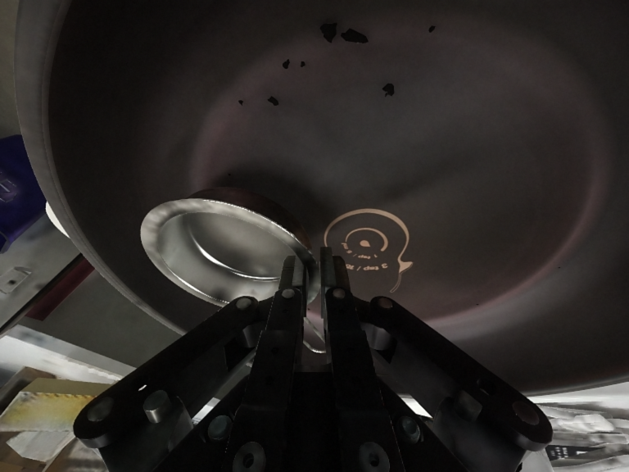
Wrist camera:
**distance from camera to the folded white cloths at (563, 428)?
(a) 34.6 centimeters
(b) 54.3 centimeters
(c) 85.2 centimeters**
a

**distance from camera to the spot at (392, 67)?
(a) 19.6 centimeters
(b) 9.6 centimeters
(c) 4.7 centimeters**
b

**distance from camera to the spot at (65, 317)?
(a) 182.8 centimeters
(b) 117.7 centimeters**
b

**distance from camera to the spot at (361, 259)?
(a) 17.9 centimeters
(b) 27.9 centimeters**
a

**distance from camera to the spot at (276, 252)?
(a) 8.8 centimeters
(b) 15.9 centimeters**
b

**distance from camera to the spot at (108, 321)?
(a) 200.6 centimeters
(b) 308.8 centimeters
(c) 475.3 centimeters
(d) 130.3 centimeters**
d

